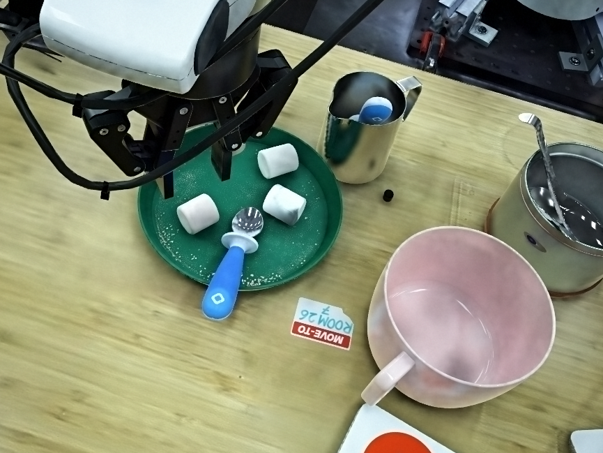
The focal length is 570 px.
Determine the distance from the silver utensil @ <576, 222> to the spot at pixel <381, 171>. Measure in cm. A rough figure will do. Format: JSON -> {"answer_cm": 19}
Depth estimate for the spoon @ <214, 306>, please. Measure in cm. A rough figure will do. Format: JSON -> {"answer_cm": 43}
What's the camera's distance to the spot at pixel <301, 426> in cm? A rough figure will do. Format: JSON -> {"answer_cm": 43}
How far is the silver utensil @ <576, 222> from where the picture was taken in cm? A rough figure will do. Format: JSON -> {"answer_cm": 54}
From where this photo was taken, how far away is the large pink container @ <497, 323> in cm? A rough figure will do. Format: JSON -> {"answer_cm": 48}
